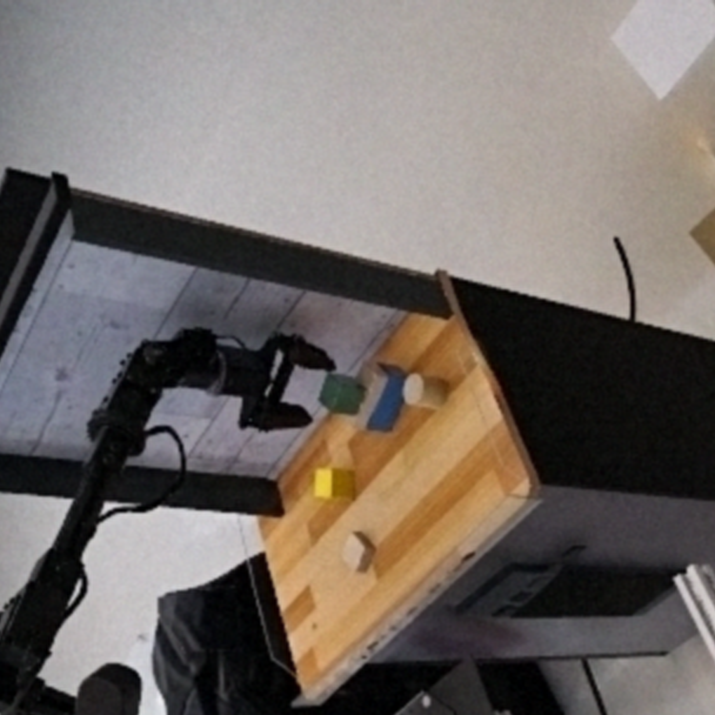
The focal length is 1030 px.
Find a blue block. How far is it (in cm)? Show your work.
Pixel: (389, 403)
Endpoints: (382, 432), (393, 364)
Span in pixels = sqrt((393 - 382)^2 + (432 - 364)^2) = 69 px
Physical span: about 6.7 cm
Distance = focal length * physical span / span in pixels = 1030 * 6.7 / 69 = 100.0 cm
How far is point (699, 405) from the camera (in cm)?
110.3
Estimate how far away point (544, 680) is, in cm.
155.5
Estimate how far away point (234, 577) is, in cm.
136.3
